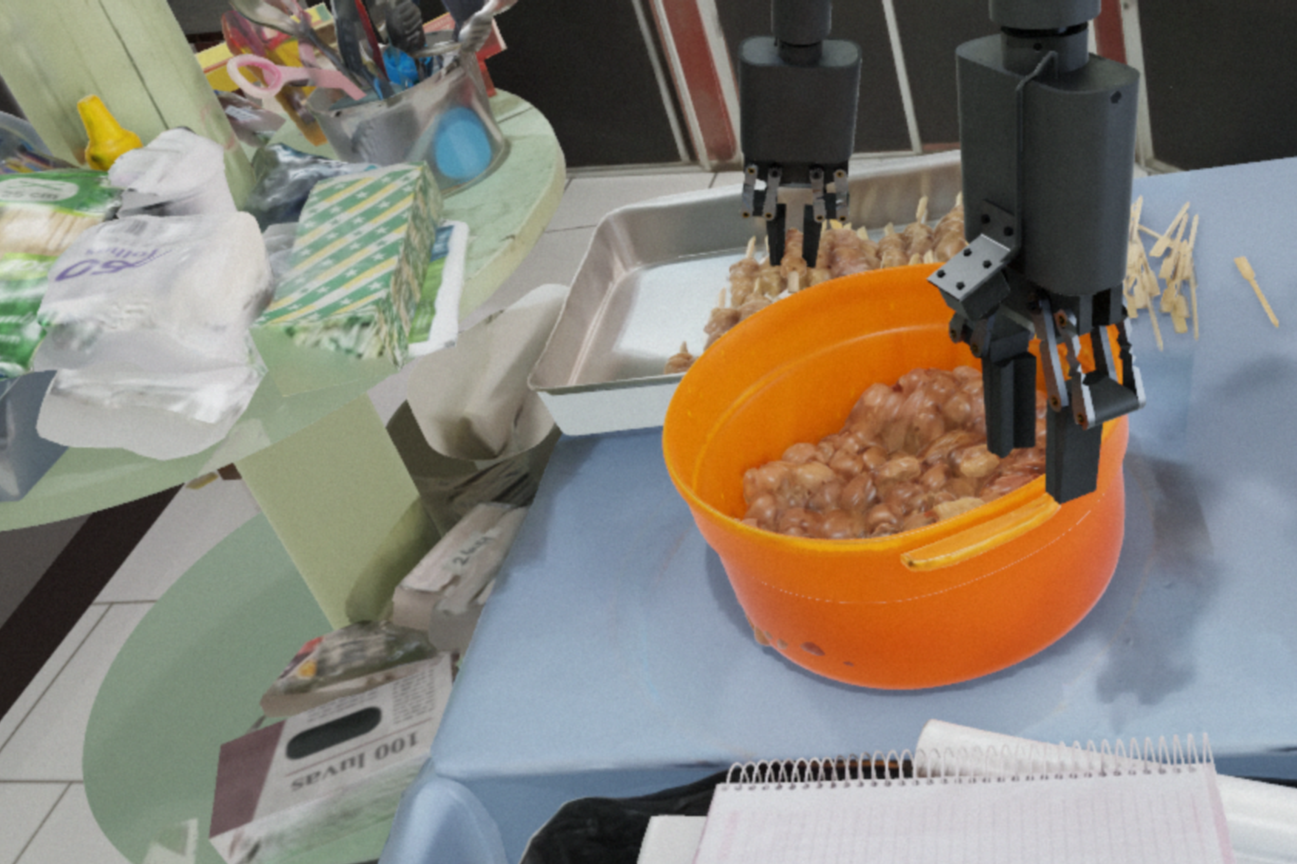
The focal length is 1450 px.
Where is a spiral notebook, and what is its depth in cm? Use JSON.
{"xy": [1077, 850], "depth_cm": 71.5}
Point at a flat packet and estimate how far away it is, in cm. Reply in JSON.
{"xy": [423, 340], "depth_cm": 89.1}
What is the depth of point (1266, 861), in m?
0.743
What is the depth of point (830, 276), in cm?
129.8
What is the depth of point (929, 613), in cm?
85.1
